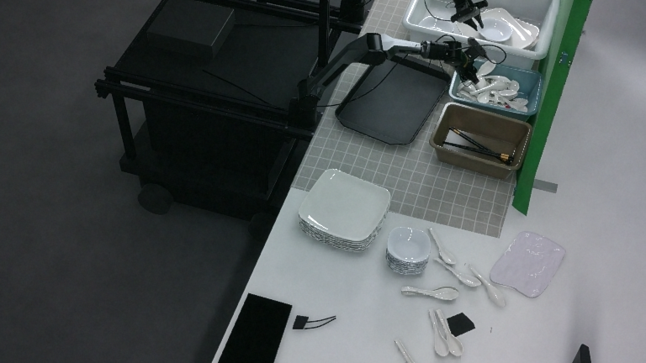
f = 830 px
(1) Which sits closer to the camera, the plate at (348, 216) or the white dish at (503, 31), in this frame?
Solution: the plate
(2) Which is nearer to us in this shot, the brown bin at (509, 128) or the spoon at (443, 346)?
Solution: the spoon
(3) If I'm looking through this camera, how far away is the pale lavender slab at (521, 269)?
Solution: 2.44 metres
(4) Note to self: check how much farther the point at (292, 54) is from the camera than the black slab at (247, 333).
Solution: 0.84 metres
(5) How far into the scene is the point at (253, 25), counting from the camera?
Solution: 3.22 metres
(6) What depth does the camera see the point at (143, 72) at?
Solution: 3.04 metres
